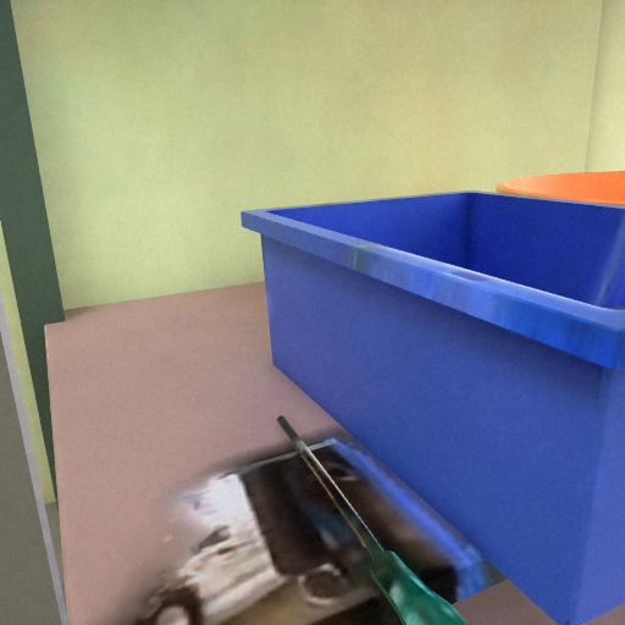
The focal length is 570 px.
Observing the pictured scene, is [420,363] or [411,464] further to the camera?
[411,464]

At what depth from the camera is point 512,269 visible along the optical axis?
0.609m

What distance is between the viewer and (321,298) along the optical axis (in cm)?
45.3

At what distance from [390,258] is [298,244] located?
12.8cm

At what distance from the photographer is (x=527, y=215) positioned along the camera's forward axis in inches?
22.82

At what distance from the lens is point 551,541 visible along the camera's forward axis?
0.267 meters

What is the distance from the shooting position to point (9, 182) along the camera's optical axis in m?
0.692

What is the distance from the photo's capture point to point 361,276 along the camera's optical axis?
0.386 metres

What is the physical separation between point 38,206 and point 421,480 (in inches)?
23.29

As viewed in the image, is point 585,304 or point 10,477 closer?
point 10,477

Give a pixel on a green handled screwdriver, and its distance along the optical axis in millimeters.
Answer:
(432, 610), 257 millimeters

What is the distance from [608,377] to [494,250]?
42.1cm

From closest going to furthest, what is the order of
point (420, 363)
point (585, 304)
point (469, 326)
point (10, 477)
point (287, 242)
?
point (10, 477)
point (585, 304)
point (469, 326)
point (420, 363)
point (287, 242)

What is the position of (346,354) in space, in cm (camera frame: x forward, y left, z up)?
(43.1, -2.5, -3.2)

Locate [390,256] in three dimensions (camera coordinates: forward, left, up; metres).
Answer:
(0.329, -0.045, 0.032)

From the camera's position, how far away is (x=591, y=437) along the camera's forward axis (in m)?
0.236

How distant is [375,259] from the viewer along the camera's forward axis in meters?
0.340

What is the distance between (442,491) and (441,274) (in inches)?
5.55
